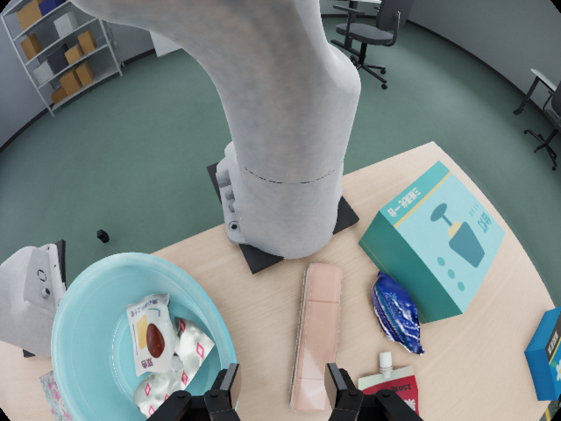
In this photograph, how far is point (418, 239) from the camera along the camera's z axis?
0.224 m

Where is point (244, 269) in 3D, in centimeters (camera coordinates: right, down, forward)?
(-4.9, 7.9, 30.8)

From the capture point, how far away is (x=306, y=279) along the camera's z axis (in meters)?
0.290

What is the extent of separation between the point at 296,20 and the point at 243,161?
135mm

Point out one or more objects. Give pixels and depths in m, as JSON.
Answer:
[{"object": "teal box", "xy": [443, 264], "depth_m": 0.207}, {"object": "dark blue snack packet", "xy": [401, 324], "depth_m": 0.234}, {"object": "white snack packet", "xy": [159, 359], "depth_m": 0.214}, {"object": "pink pencil case", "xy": [321, 324], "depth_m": 0.243}]

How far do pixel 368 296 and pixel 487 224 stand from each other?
0.636 feet

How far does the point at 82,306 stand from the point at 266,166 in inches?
11.21

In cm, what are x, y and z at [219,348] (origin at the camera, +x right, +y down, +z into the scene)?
(-5.3, 12.1, 17.8)

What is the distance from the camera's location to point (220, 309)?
27.9 cm

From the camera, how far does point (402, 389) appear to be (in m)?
0.201

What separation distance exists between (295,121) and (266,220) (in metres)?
0.135

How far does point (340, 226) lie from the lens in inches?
12.78

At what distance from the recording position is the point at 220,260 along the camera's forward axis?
1.033 feet

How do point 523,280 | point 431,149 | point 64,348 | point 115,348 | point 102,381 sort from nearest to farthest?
1. point 64,348
2. point 102,381
3. point 115,348
4. point 523,280
5. point 431,149

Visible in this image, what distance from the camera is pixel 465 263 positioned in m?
0.205

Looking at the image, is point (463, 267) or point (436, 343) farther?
point (436, 343)

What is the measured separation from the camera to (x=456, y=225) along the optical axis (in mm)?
230

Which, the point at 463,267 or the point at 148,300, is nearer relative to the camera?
the point at 463,267
